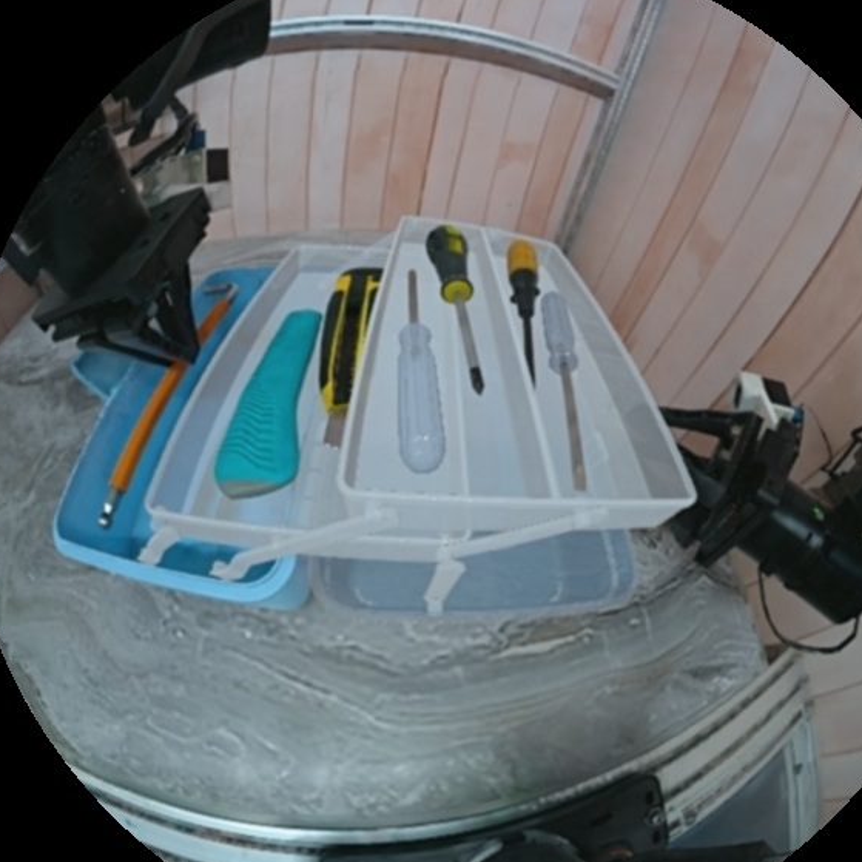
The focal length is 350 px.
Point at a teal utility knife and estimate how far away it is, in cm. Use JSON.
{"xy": [253, 458], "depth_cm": 12.1}
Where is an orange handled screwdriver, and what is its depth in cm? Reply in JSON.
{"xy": [523, 261], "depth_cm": 20.6}
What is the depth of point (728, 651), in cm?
20.1
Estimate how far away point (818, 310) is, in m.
0.199
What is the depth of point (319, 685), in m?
0.149
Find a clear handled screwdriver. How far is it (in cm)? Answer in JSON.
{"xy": [420, 455], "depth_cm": 10.8}
